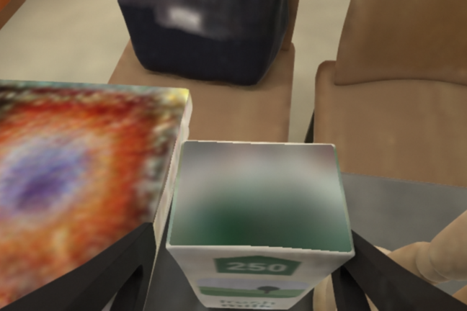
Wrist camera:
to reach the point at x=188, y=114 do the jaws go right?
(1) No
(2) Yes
1
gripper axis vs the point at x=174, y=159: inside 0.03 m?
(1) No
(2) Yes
1
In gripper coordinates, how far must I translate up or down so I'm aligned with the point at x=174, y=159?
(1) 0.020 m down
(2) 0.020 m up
1
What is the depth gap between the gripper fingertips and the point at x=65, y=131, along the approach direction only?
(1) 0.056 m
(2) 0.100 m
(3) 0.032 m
2
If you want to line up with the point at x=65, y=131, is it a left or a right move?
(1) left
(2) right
1
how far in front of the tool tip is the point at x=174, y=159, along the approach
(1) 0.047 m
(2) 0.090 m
2
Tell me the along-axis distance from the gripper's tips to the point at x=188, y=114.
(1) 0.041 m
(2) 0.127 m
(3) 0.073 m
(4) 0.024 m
2
